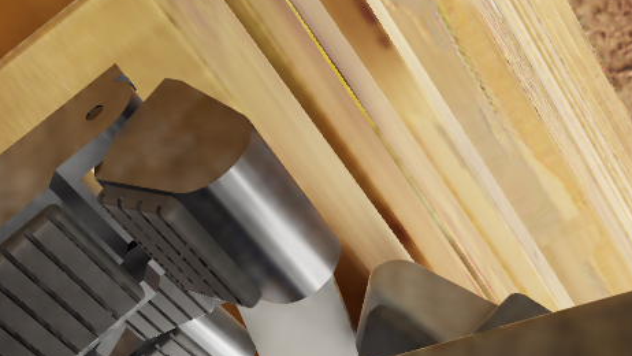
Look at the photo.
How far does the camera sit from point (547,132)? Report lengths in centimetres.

About 50.1 centimetres.

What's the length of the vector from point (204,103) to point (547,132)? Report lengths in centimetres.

About 41.7 centimetres.

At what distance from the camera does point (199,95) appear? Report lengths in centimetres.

About 11.2 centimetres.

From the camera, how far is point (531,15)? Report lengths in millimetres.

About 924 millimetres.

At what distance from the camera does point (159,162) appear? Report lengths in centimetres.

About 10.6 centimetres.

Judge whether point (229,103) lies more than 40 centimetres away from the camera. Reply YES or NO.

NO.

